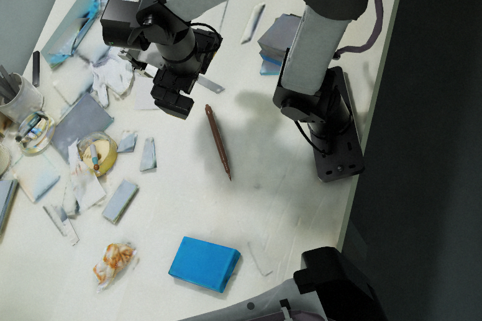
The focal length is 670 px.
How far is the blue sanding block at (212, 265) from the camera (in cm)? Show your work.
Real span ≈ 9.8 cm
Edge pixels: (176, 253), (232, 272)
Apparent span = √((232 − 176)² + (272 − 253)²) = 59 px
Depth = focal length × real span ÷ apparent span = 670 × 9.8 ÷ 59 = 111.3 cm
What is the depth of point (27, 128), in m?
1.363
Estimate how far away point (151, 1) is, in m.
0.849
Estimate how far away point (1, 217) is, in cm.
130.7
